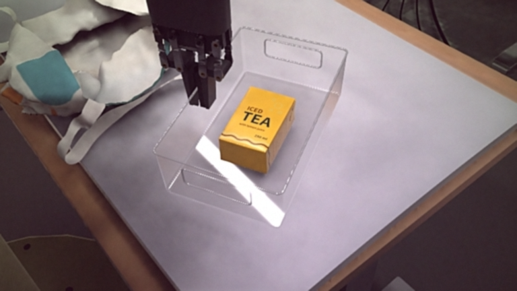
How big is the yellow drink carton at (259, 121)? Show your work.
Real size ~ 10.9 cm
Edge pixels: (237, 165), (275, 93)
Apparent size = sqrt((275 - 237)**2 + (165 - 93)**2) = 81 px
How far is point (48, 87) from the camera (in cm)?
67.6
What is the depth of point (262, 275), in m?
0.56
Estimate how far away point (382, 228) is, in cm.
59.4
